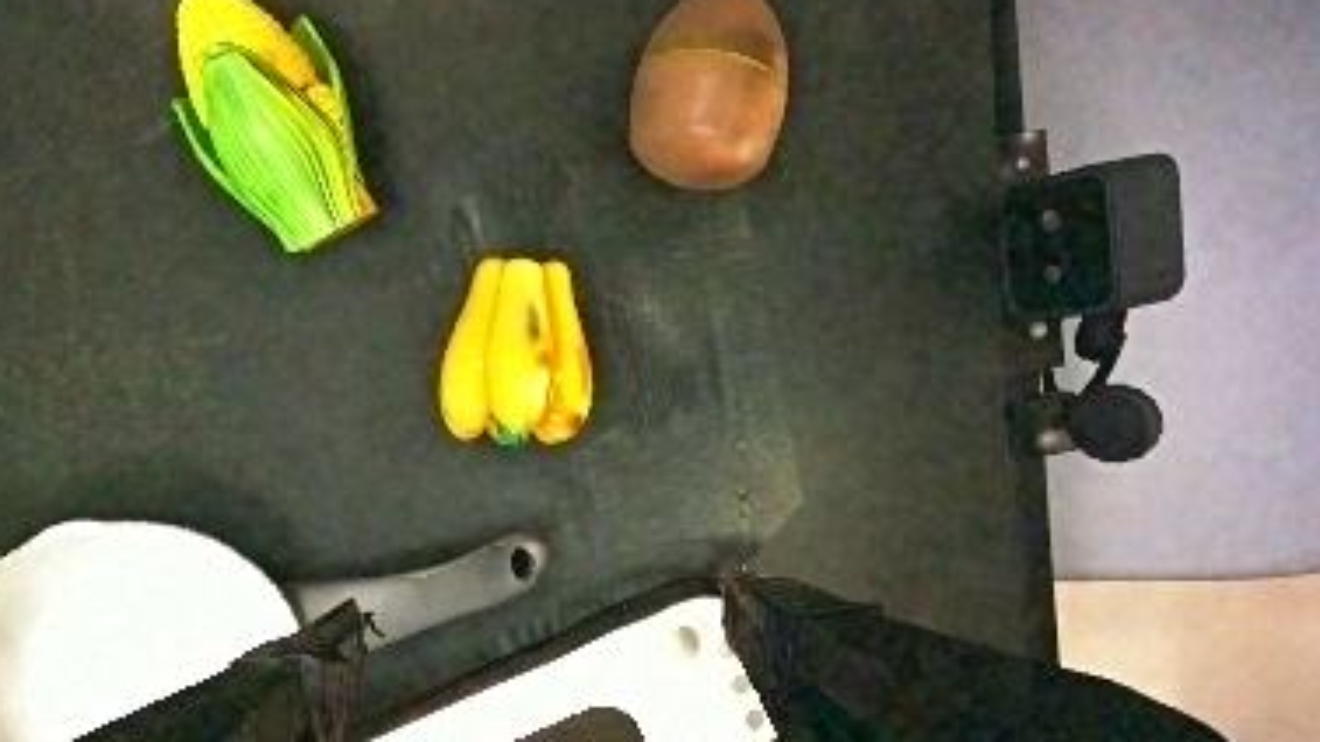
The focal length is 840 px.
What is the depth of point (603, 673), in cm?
28.1
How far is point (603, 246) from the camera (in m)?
0.29
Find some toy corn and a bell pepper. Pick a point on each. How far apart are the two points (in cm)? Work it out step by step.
Toy corn: pixel (299, 141), depth ≈ 24.1 cm
Bell pepper: pixel (516, 327), depth ≈ 25.4 cm
Difference in the image plane ≈ 8.0 cm
Depth difference = 25.4 - 24.1 = 1.3 cm
Straight-line distance = √(difference in the image plane² + depth difference²) = √(8.0² + 1.3²) = 8.1 cm
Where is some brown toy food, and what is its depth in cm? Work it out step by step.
Location: (695, 138)
Edges: (634, 85), (787, 85)
Size in the image = 787 - 634 = 153 px
Physical size ≈ 4.5 cm
Depth = focal length · physical size / size in the image = 840 · 4.5 / 153 = 24.7 cm
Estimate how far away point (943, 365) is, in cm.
30.7
